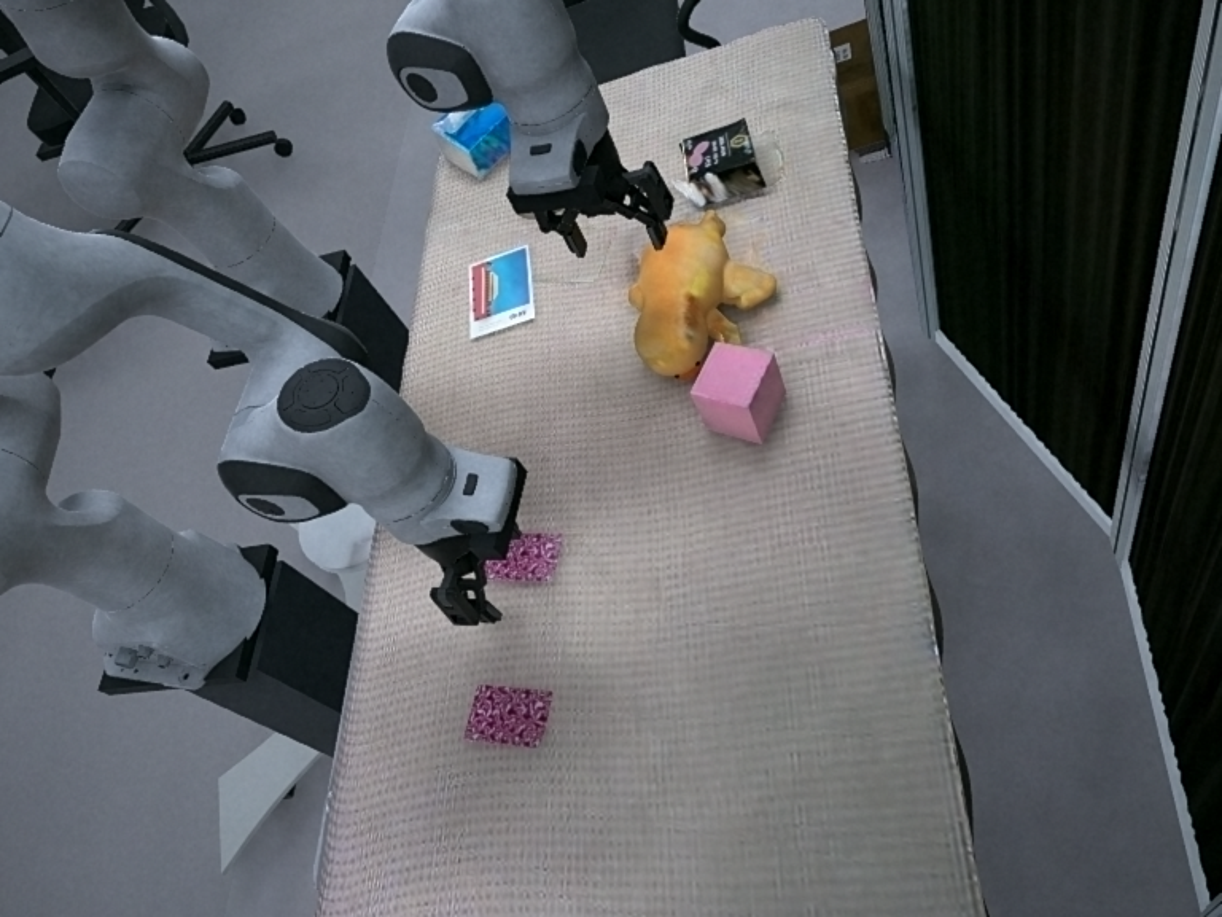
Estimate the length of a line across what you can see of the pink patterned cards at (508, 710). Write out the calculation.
Real span ~ 5.7 cm
Opposite edges: (504, 744), (511, 687)
Span in the image = sqrt((511 - 504)**2 + (744 - 687)**2) = 57 px
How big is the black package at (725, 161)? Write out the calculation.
Real span ~ 9.1 cm
Opposite edges: (686, 174), (755, 152)
Span in the image = sqrt((755 - 686)**2 + (174 - 152)**2) = 72 px
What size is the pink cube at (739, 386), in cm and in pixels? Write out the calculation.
Real span ~ 9.9 cm
Opposite edges: (726, 434), (750, 347)
Span in the image = sqrt((750 - 726)**2 + (434 - 347)**2) = 90 px
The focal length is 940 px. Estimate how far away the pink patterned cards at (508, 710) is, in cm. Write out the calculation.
Distance = focal length * real span / span in the image = 940 * 5.7 / 57 = 94.0 cm
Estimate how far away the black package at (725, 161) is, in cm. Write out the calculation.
Distance = focal length * real span / span in the image = 940 * 9.1 / 72 = 118.8 cm
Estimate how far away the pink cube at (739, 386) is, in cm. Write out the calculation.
Distance = focal length * real span / span in the image = 940 * 9.9 / 90 = 103.4 cm
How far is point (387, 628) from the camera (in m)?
1.061
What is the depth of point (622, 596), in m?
0.980
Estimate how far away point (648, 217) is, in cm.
96.9
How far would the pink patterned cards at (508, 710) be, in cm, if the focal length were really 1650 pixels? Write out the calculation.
Distance = focal length * real span / span in the image = 1650 * 5.7 / 57 = 165.0 cm
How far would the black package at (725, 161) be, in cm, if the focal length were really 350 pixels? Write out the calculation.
Distance = focal length * real span / span in the image = 350 * 9.1 / 72 = 44.2 cm
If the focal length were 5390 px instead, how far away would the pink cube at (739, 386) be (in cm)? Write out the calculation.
Distance = focal length * real span / span in the image = 5390 * 9.9 / 90 = 592.9 cm
